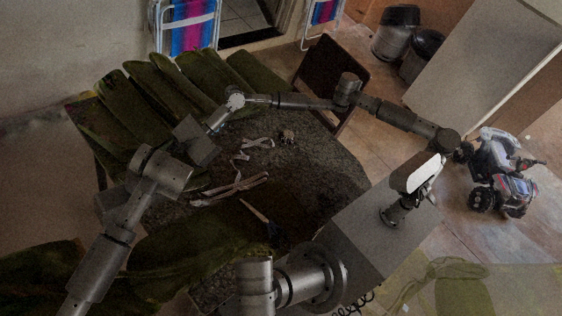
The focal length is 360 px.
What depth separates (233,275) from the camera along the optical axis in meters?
1.080

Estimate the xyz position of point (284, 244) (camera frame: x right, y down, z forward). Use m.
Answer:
(0.010, 0.277, 1.165)

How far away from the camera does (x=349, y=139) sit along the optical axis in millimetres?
2729

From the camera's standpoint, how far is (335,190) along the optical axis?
4.594 ft

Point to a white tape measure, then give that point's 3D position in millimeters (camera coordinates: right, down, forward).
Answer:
[248, 182], at (-117, 86, 1289)

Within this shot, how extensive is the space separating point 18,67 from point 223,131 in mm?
1228

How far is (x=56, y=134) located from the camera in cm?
202.4

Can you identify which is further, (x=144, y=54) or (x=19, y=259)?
(x=144, y=54)

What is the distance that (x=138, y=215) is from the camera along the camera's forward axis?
61.0 cm

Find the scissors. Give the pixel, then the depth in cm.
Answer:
[273,226], 119.8 cm

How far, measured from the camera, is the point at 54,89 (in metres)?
2.066

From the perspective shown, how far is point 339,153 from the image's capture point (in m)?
1.534

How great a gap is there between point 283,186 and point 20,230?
1.272m

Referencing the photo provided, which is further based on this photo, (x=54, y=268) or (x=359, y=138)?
(x=359, y=138)

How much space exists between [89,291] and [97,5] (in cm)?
176.8

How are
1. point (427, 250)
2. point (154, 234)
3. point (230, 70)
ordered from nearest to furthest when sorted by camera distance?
point (154, 234)
point (230, 70)
point (427, 250)

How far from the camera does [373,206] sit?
918mm

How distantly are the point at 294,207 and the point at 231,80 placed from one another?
1.807 ft

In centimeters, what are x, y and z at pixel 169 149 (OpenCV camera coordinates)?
(-35.3, -2.6, 114.6)
